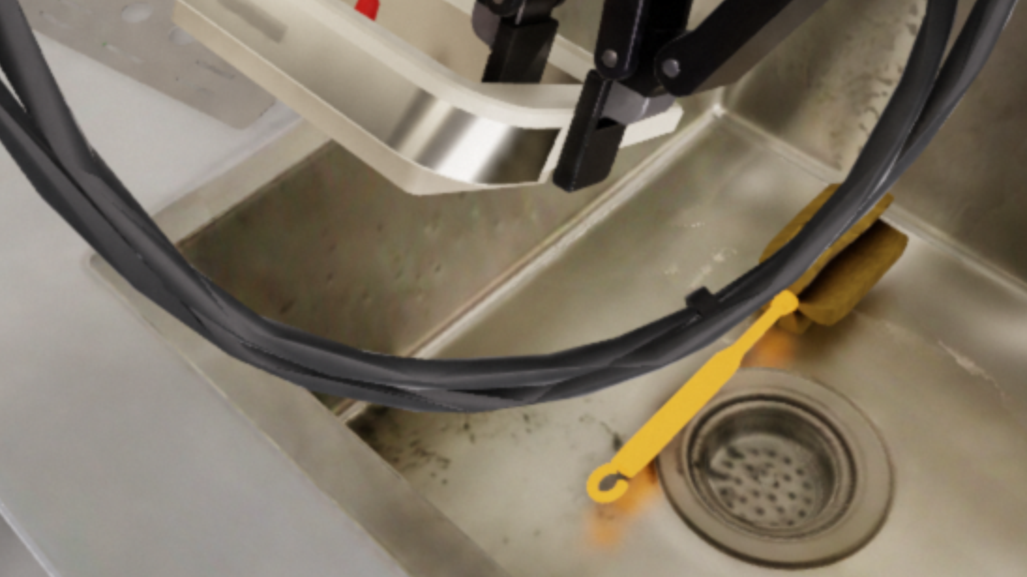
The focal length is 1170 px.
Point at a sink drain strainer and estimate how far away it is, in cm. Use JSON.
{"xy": [754, 473], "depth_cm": 59.8}
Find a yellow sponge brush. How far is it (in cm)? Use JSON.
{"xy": [831, 289], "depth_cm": 60.2}
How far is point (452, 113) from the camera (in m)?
0.31
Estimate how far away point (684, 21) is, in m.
0.32
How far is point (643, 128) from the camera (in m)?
0.37
